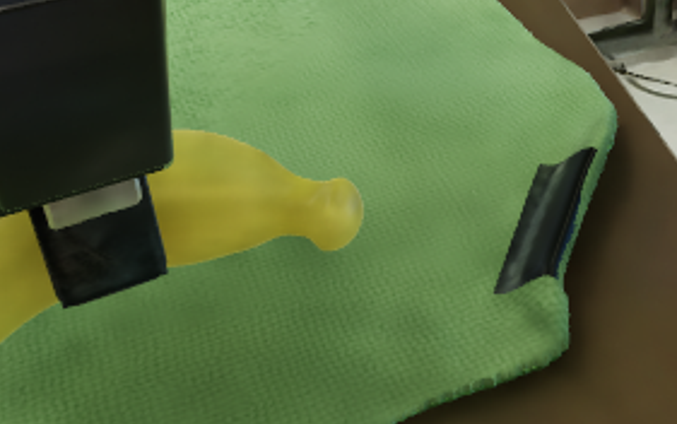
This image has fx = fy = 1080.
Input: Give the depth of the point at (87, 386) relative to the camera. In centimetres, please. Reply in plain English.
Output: About 24.0 cm from the camera.
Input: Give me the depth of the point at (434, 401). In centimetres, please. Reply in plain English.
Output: Roughly 22.6 cm from the viewpoint.
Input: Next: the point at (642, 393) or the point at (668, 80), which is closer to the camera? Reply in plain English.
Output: Closer: the point at (642, 393)
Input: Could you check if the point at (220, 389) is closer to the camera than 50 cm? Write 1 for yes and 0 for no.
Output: 1
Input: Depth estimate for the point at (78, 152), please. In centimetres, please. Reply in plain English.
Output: Its depth is about 16.7 cm.
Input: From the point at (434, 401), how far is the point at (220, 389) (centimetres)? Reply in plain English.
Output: Roughly 4.5 cm in a straight line.
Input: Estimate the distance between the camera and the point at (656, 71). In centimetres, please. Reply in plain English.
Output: 160.5 cm or so.
